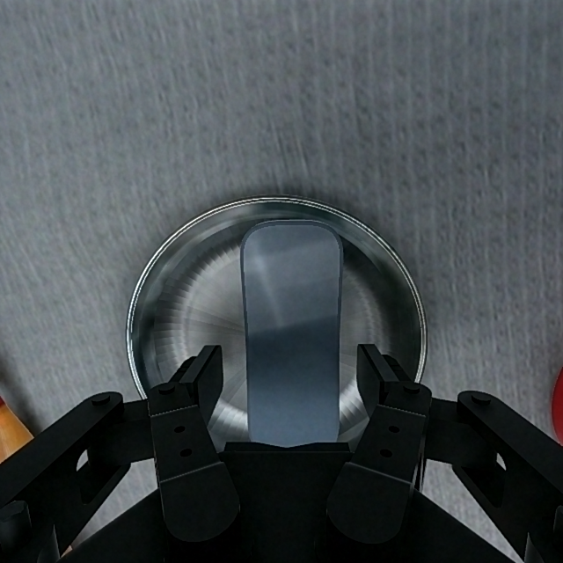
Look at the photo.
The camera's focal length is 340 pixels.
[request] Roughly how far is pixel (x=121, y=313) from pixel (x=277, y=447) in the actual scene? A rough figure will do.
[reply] 12 cm
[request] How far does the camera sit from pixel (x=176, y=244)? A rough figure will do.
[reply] 15 cm
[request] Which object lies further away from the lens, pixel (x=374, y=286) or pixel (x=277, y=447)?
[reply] Pixel (x=374, y=286)
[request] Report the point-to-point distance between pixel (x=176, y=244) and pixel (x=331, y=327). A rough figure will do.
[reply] 8 cm
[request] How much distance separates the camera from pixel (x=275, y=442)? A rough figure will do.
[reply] 14 cm
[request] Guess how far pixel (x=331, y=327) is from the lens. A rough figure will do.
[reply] 13 cm
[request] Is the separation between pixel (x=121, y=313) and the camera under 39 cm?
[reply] Yep
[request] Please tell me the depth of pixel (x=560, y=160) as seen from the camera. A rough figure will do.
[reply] 15 cm
